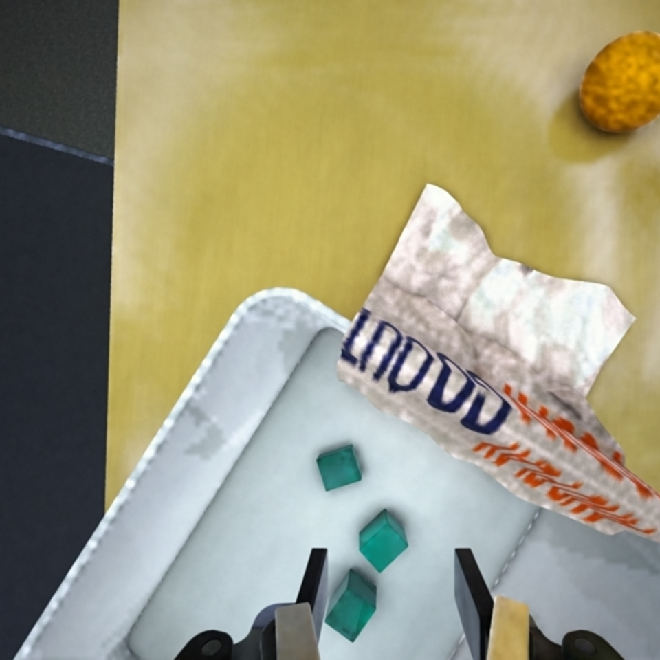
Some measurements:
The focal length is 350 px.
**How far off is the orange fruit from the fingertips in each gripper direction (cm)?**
Right: 19 cm, up: 30 cm, forward: 13 cm

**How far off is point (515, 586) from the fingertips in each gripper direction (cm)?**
Right: 11 cm, down: 11 cm, forward: 14 cm

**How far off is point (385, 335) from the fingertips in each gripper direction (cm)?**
Left: 0 cm, up: 10 cm, forward: 1 cm

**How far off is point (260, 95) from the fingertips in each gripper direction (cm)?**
Left: 12 cm, up: 33 cm, forward: 19 cm

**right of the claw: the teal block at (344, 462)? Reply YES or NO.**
NO

